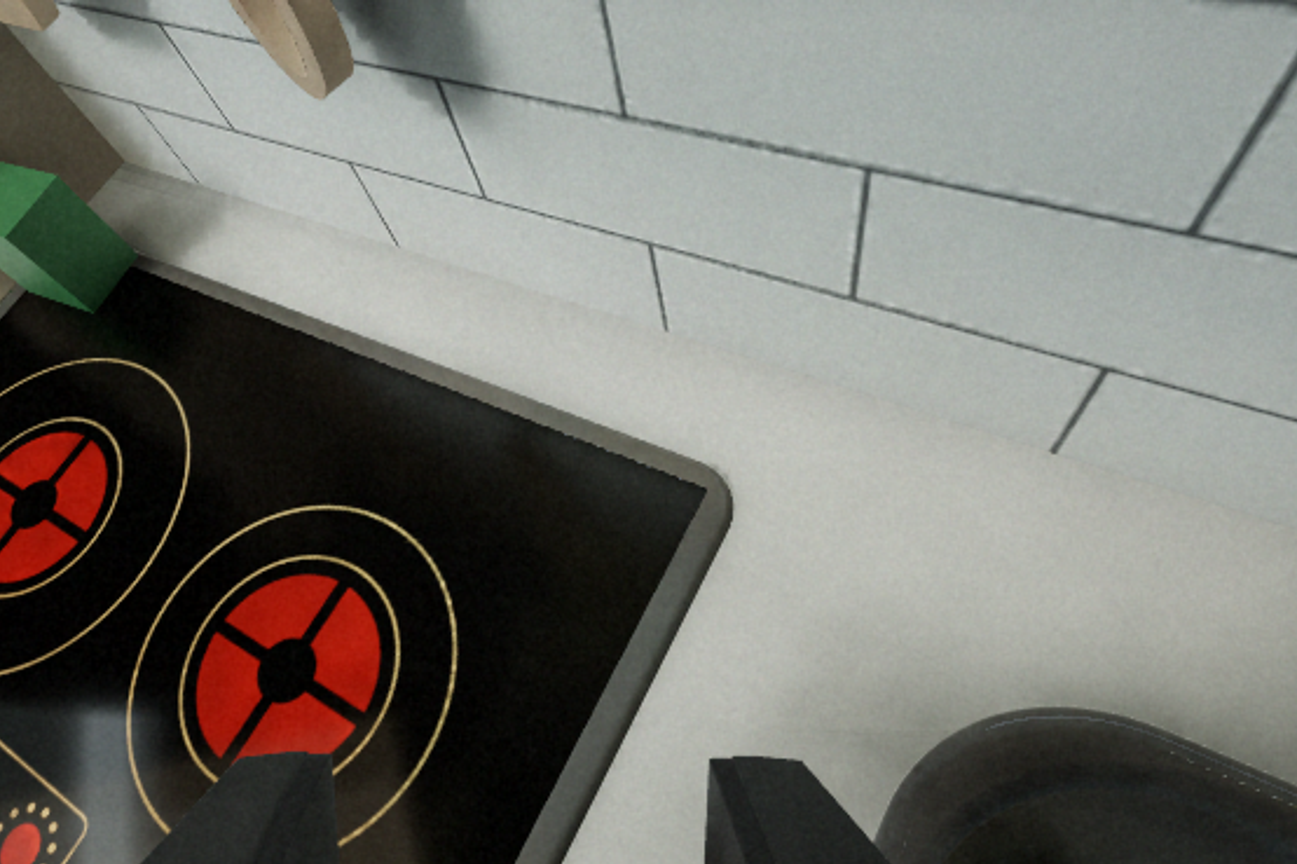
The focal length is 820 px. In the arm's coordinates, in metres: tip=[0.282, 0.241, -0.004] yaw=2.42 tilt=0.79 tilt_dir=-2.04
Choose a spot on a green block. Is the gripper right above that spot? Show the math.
Green block: pixel (10, 221)
Going straight down, the gripper lands at: (611, 842)
Offset right in the image ≈ -0.178 m
Offset up in the image ≈ 0.179 m
Image right, in the arm's axes = (cos(yaw), sin(yaw)) = (cos(2.42), sin(2.42)) = (-0.751, 0.661)
Image up, in the arm's axes = (-sin(yaw), cos(yaw)) = (-0.661, -0.751)
Move = offset right × image right + offset up × image up = -0.178 × (-0.751, 0.661) + 0.179 × (-0.661, -0.751) = (0.015, -0.252) m
New position = tip + move = (0.282, 0.241) + (0.015, -0.252) = (0.297, -0.011) m
Length of the move = √(0.015² + (-0.252)²) = 0.252 m
Lined up (within 0.02 m)? 0.252 ≥ 0.02, so no
